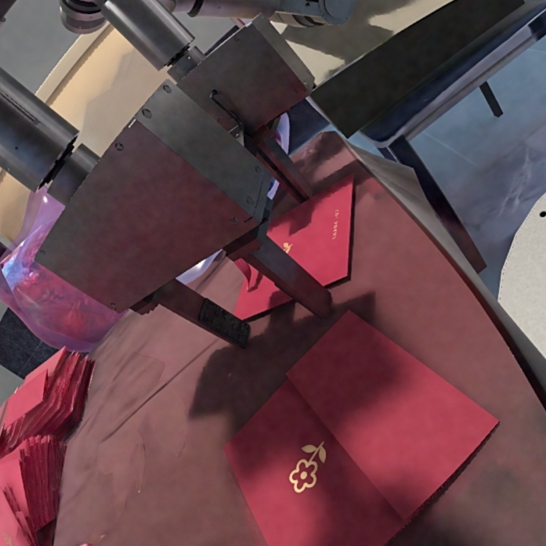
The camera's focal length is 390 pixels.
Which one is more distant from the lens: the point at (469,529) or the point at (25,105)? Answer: the point at (25,105)
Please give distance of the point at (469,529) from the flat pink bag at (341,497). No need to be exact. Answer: around 3 inches
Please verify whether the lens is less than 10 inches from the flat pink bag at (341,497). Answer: yes
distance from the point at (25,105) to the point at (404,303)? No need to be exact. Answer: around 10 inches
